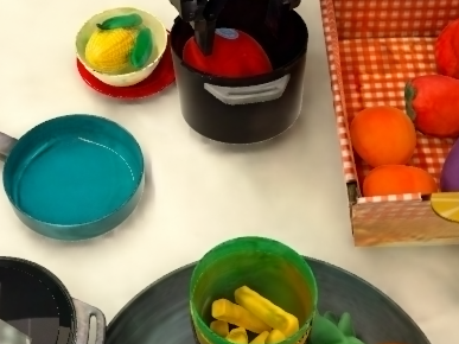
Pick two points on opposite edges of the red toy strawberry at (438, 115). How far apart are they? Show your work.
Actual size ≈ 5.2 cm
Edges: (438, 75), (438, 137)
Apparent size = 137 − 75 = 62 px
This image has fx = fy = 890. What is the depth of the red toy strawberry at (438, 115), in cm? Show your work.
Depth = focal length × actual size / apparent size = 890 × 5.2 / 62 = 74.6 cm
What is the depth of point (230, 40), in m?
0.73
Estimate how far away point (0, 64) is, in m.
0.82
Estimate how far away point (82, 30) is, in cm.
79.4
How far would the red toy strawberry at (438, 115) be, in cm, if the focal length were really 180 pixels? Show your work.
Depth = focal length × actual size / apparent size = 180 × 5.2 / 62 = 15.1 cm
